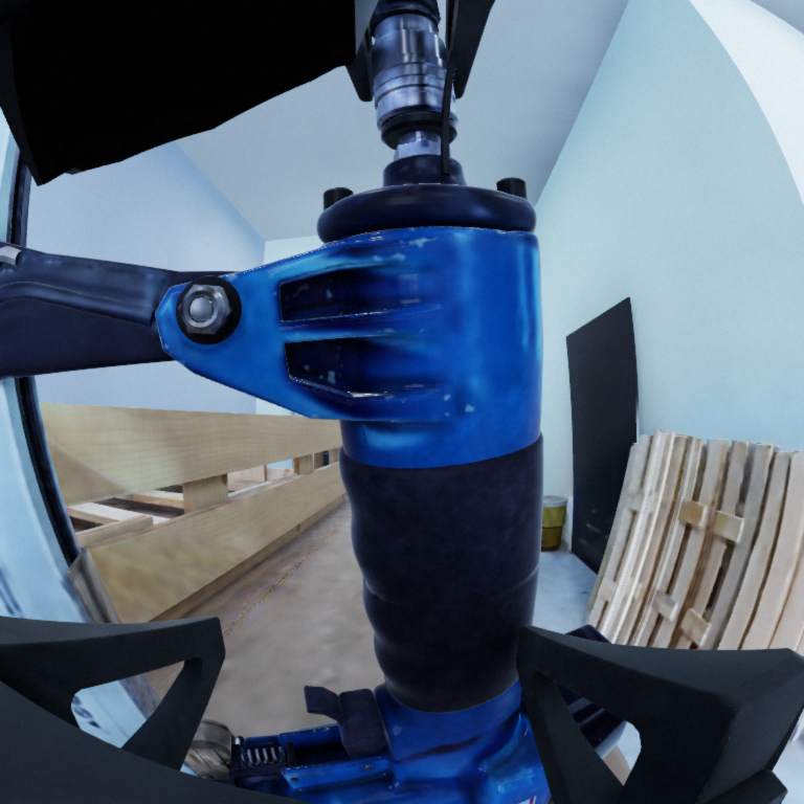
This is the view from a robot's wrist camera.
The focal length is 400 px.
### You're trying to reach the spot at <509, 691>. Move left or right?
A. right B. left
A.

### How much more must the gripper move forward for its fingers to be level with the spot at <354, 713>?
1.1 cm.

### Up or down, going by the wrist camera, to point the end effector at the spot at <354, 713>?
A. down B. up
A.

